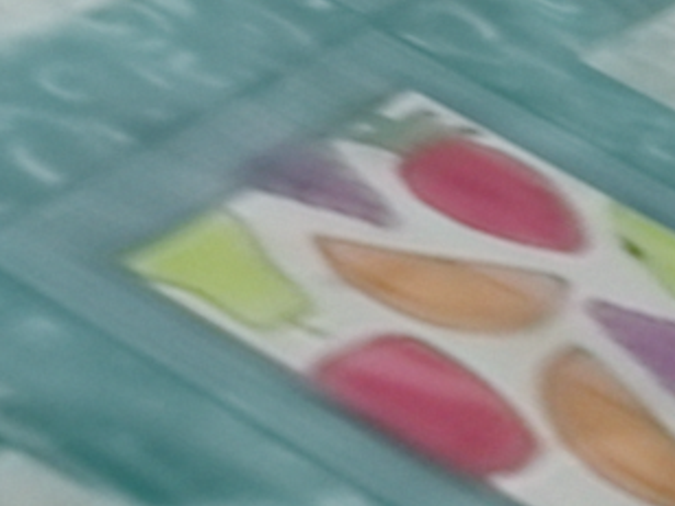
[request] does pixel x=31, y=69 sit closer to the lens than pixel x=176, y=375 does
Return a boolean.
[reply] false
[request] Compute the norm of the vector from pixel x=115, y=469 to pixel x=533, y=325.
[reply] About 2.9 inches apart.
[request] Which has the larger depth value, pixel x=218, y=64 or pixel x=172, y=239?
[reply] I'd go with pixel x=218, y=64.
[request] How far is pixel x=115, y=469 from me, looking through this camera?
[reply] Around 9.5 inches.
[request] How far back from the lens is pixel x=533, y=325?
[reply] 11.7 inches or so.
